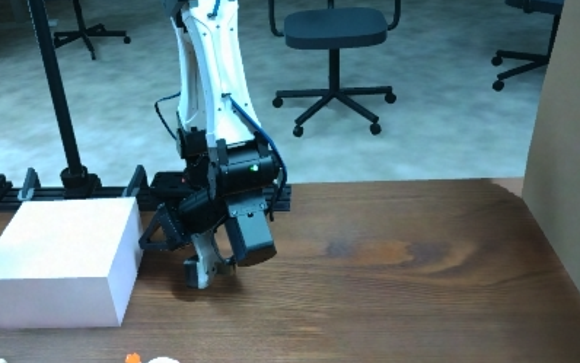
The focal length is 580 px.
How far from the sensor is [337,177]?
2.525 meters

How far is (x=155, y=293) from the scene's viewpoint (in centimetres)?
85.5

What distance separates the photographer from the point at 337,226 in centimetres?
98.3

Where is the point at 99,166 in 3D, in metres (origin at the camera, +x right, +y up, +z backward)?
(-0.899, 0.068, -2.681)

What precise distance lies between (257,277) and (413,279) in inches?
8.91

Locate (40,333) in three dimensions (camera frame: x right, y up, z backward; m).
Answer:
(-0.350, -0.213, -0.792)

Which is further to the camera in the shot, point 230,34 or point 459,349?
point 459,349

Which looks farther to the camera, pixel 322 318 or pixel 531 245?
pixel 531 245

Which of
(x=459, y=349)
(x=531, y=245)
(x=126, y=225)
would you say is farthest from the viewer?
(x=531, y=245)

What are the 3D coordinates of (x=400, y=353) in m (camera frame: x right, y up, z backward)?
(0.136, -0.215, -0.754)

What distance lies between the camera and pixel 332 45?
2636 millimetres

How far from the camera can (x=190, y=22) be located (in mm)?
700

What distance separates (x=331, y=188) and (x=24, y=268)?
549mm

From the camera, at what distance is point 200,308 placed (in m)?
0.827

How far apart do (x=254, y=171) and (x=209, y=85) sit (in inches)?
4.68

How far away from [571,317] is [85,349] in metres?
0.640

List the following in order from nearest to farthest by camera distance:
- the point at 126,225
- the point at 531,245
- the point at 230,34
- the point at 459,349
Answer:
1. the point at 230,34
2. the point at 459,349
3. the point at 126,225
4. the point at 531,245

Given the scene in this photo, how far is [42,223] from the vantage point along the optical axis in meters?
0.855

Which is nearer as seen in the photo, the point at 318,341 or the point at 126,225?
the point at 318,341

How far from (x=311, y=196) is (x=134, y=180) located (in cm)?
32.4

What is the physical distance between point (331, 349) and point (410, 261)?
0.697ft

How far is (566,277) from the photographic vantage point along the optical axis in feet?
2.840

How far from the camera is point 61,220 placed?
86.0 cm
